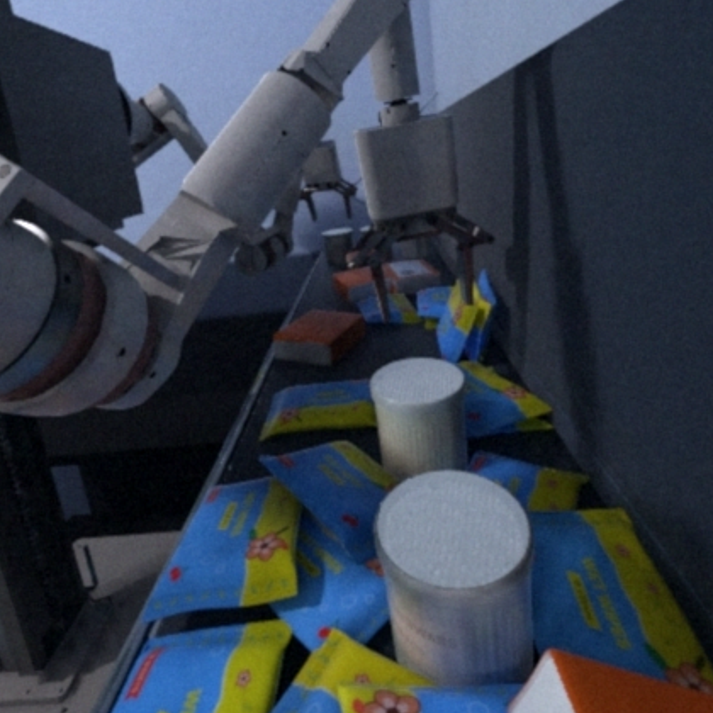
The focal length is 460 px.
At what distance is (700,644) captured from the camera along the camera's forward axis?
26.9cm

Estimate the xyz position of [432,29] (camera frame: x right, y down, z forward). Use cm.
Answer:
(20.0, -88.5, 106.2)

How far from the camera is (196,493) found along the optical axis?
175.1 centimetres

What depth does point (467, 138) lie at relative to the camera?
2.022 feet

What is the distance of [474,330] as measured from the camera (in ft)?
1.849

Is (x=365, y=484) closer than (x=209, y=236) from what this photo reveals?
No

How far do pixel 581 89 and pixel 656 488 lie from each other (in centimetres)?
24.7

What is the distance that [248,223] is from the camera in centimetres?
25.8

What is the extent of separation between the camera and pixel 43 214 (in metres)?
0.542

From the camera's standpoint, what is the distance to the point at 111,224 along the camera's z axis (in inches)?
27.42

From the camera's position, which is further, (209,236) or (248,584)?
(248,584)

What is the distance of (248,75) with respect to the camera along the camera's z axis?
113.5cm

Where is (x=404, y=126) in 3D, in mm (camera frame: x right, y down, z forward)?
(41, -202, 359)

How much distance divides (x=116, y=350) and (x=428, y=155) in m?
0.296

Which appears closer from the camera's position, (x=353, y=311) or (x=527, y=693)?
(x=527, y=693)

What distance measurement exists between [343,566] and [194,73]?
130.6 centimetres

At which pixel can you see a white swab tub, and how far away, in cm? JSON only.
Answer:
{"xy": [467, 525], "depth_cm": 25.7}

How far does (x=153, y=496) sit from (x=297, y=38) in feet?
5.159
